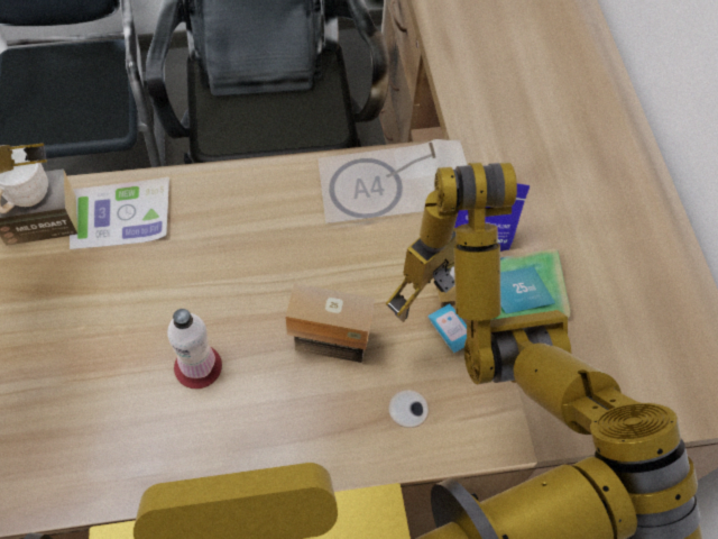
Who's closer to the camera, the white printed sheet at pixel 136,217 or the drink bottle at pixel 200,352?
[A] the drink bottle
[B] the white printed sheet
[A] the drink bottle
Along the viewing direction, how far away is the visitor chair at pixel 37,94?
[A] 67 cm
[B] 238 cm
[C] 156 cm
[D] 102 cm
[B] 238 cm
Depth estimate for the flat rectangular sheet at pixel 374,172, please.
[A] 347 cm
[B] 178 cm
[B] 178 cm
